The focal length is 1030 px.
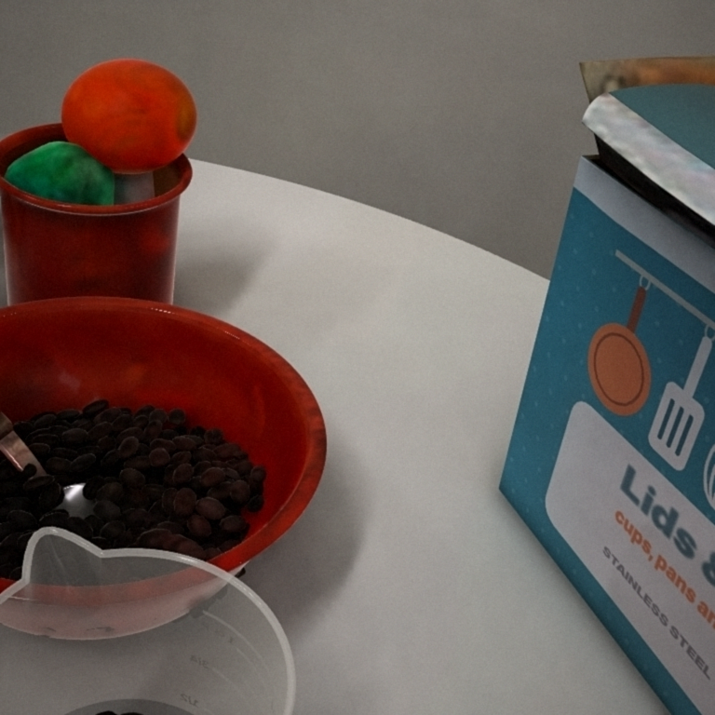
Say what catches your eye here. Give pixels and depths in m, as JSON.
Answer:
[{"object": "orange ball", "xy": [111, 98], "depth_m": 0.450}]

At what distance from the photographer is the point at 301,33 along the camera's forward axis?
2.712 feet

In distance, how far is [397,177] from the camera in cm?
87.2

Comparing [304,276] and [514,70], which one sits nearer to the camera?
[304,276]

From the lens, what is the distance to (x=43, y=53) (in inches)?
35.20

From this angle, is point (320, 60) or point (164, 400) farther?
point (320, 60)

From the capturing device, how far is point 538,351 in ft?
1.35

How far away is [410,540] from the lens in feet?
1.38

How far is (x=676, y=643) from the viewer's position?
35.8 centimetres

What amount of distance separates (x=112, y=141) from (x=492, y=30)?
424 mm

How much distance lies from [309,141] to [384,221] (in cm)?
25.8

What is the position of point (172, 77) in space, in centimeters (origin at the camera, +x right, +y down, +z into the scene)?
(-8.4, -12.7, 46.9)

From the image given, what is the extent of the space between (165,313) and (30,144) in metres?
0.13

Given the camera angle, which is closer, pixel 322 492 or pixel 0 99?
pixel 322 492

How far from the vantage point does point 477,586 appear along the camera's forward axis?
404 mm

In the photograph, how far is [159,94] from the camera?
456 mm

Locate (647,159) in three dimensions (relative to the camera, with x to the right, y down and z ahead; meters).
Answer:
(0.091, -0.062, 0.325)

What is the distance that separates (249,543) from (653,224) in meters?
0.17
